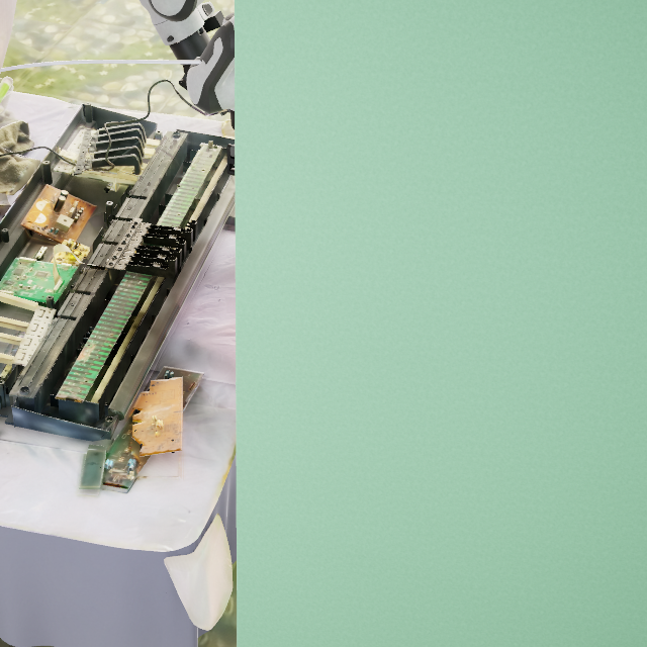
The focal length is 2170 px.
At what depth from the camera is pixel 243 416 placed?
2.387 meters

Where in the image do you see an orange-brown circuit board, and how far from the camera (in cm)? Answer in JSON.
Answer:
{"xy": [152, 420], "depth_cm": 356.0}

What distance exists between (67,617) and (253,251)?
138.2cm

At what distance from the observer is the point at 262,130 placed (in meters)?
2.171

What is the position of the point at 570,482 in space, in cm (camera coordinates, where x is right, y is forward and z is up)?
(26.4, 231.6, -17.0)

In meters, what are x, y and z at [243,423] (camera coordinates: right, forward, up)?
(-0.089, 2.393, -0.110)

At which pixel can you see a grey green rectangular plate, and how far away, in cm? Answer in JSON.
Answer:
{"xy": [88, 476], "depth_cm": 347.2}

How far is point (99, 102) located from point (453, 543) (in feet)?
11.432

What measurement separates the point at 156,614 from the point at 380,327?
1298mm

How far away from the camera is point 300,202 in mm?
2207

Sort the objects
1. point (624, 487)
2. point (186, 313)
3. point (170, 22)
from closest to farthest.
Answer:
point (624, 487) < point (186, 313) < point (170, 22)

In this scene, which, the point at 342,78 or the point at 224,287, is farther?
the point at 224,287

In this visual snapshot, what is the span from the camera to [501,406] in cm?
228.4

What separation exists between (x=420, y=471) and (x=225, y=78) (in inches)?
57.89

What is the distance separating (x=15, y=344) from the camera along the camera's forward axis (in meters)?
3.720

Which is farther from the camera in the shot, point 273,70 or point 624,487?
point 624,487

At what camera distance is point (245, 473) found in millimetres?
2434

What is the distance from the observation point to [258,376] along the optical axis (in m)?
2.350

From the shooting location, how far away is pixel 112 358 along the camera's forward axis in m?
3.706
